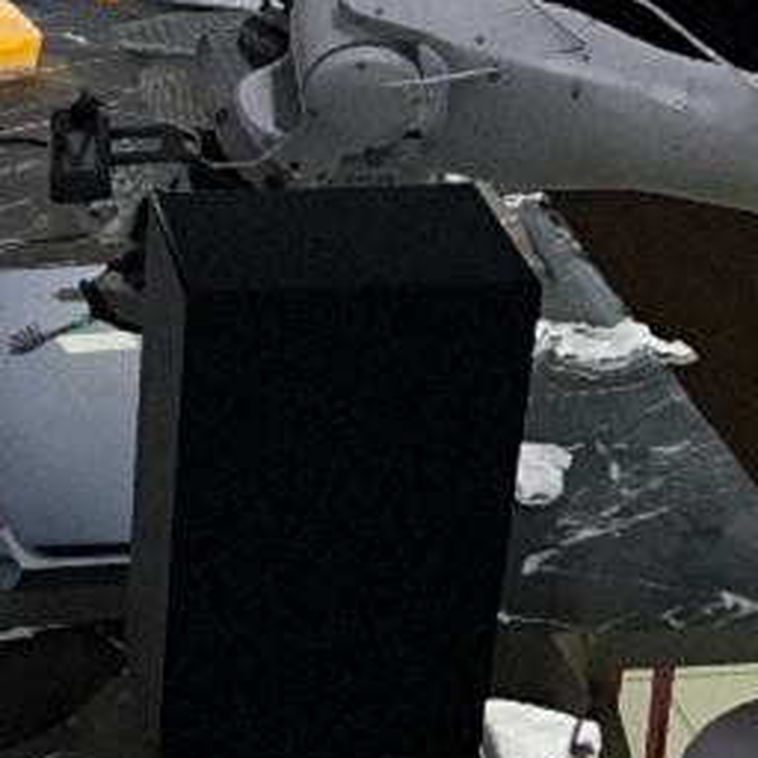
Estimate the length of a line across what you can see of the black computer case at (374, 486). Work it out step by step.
True size ~ 20.4 cm
Edges: (133, 474), (514, 494)
Size in the image = sqrt((514 - 133)**2 + (494 - 474)**2) = 382 px
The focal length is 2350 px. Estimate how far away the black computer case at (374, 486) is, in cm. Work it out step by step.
Depth = focal length * true size / size in the image = 2350 * 20.4 / 382 = 125.5 cm
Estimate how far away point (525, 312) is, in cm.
116.5
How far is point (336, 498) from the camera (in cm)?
119.5
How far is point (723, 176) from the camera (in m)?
1.37
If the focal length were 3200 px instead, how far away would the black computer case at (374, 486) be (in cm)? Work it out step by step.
Depth = focal length * true size / size in the image = 3200 * 20.4 / 382 = 170.9 cm
